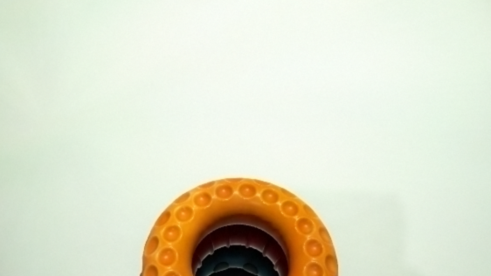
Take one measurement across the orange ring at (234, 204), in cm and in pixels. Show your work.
Actual size ≈ 8.6 cm
Edges: (142, 256), (336, 256)
Size in the image = 336 - 142 = 194 px
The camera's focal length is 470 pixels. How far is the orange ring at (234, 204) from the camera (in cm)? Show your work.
Depth = focal length * actual size / size in the image = 470 * 8.6 / 194 = 20.8 cm
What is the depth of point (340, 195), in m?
0.32
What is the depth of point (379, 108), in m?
0.37
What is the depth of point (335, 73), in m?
0.39
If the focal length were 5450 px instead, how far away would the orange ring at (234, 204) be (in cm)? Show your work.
Depth = focal length * actual size / size in the image = 5450 * 8.6 / 194 = 241.6 cm
